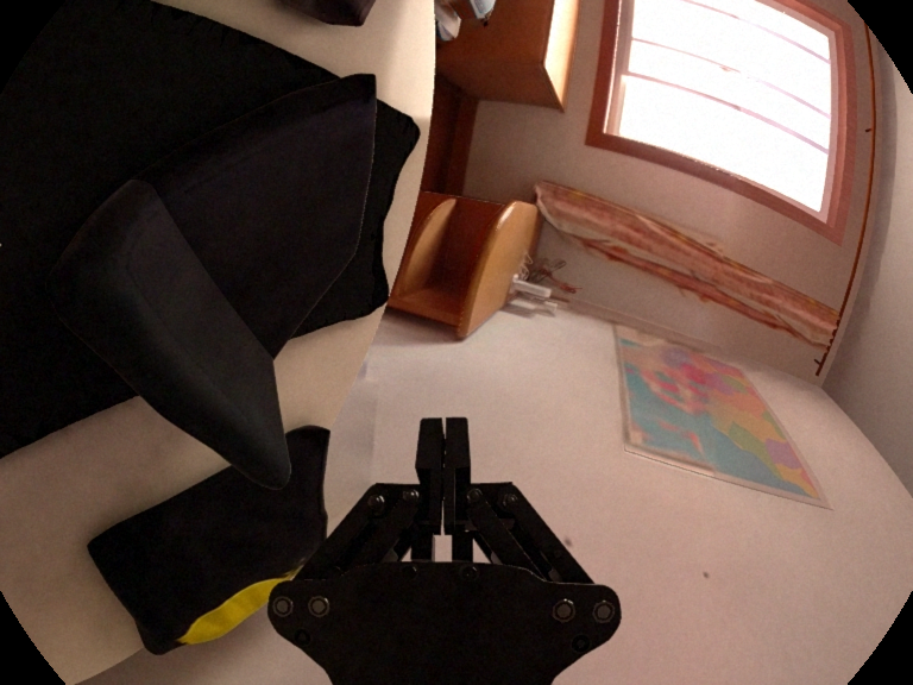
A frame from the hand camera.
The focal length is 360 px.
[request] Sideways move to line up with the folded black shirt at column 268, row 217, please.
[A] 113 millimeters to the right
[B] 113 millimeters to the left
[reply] [B]
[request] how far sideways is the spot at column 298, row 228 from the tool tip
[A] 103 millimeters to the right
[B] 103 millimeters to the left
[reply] [B]
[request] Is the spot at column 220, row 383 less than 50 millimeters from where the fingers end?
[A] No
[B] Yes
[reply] [A]
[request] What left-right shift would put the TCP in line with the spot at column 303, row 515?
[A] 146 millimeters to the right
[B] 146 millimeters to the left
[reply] [B]
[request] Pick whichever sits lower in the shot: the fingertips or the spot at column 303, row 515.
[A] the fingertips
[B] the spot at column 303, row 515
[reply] [B]
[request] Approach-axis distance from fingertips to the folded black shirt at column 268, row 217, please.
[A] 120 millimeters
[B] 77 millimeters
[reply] [A]
